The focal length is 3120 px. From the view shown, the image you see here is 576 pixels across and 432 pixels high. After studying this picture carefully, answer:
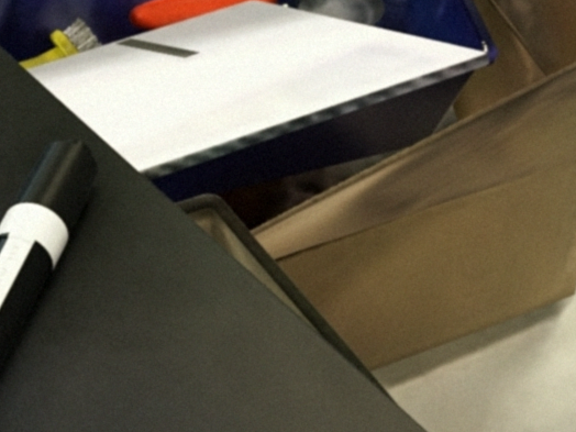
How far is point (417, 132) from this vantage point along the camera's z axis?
1.787 m

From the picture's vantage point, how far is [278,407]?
811 millimetres

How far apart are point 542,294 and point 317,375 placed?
1.027 meters

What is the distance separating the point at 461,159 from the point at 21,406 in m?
0.899

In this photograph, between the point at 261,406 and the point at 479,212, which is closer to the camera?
the point at 261,406

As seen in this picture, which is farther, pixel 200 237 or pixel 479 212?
pixel 479 212

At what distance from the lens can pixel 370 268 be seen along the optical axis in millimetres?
1732

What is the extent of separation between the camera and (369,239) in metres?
1.713

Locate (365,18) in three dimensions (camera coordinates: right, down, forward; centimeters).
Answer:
(4.3, -11.0, 173.2)

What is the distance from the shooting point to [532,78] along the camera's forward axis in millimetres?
1824

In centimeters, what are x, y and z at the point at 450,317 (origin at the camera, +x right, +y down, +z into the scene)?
(9.4, 5.9, 180.5)

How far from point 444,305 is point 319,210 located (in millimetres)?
190

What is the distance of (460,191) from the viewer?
172.2 cm

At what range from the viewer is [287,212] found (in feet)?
5.205

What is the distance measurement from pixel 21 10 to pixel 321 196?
244mm

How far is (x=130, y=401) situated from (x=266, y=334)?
44 mm

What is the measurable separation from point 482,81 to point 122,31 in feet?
0.761

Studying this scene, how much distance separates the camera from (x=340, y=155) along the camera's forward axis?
1.776 m

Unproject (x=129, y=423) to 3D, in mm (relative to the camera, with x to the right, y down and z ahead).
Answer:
(-41, 54, 803)

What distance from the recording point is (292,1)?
1.774 meters
